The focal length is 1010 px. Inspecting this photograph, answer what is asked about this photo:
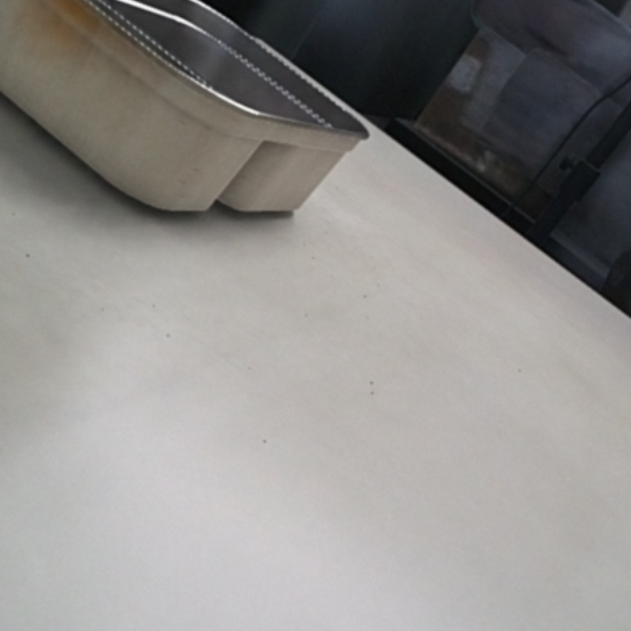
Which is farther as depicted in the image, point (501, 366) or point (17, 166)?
point (501, 366)

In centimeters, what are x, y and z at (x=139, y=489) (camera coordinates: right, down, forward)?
(-4.8, 4.8, 27.7)

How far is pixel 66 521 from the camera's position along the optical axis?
0.811 ft

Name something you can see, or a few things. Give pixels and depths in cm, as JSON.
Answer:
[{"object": "steel lunch box", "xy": [93, 21], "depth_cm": 44.3}]

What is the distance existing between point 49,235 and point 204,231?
12.0 cm

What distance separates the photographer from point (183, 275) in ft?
1.405

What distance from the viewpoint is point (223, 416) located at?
34.2 centimetres

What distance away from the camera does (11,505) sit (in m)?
0.240

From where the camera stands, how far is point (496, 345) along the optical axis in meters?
0.644

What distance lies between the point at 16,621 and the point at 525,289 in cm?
70.3

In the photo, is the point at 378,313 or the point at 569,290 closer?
the point at 378,313

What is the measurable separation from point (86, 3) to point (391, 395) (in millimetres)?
216

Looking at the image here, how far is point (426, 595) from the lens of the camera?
32.0cm

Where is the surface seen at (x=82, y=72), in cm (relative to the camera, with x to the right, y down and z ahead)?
(-10.3, -10.7, 45.2)

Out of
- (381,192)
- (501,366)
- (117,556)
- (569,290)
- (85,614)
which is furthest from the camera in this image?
(569,290)

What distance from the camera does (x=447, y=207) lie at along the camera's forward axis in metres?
0.981

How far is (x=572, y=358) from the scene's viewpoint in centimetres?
74.5

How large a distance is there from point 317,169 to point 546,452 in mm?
204
